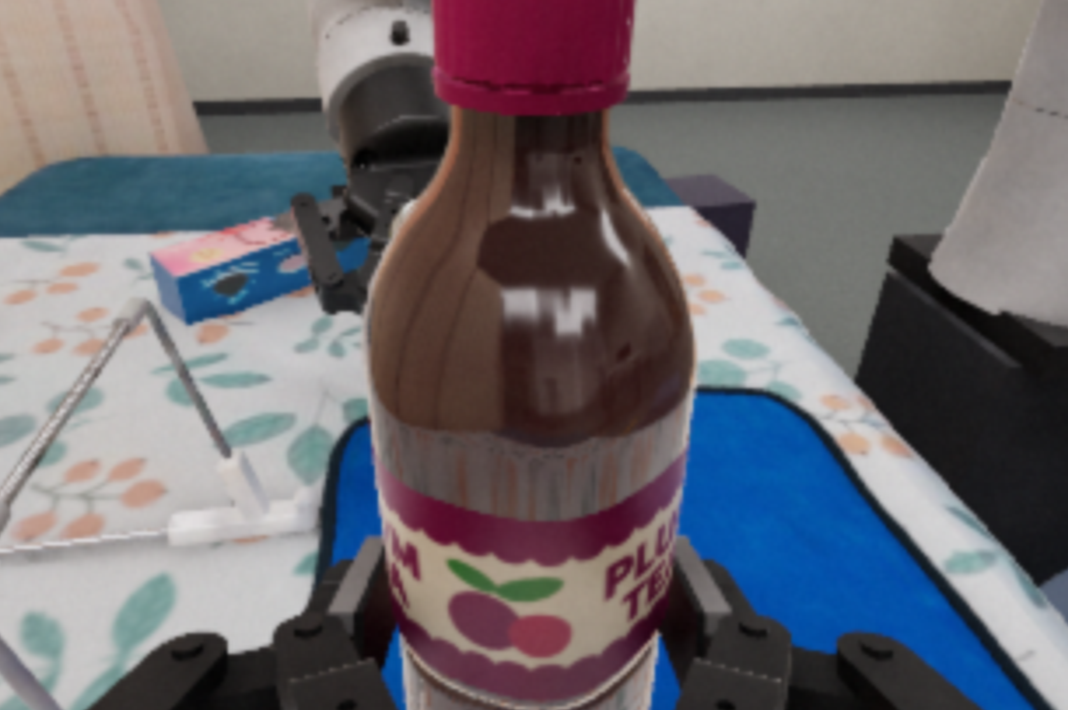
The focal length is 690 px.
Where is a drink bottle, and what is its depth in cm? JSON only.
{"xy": [505, 424], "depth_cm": 10.2}
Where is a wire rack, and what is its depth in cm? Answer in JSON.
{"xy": [250, 494], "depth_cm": 32.0}
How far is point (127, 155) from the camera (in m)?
0.828
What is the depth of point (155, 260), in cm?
49.4
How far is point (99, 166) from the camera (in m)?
0.800
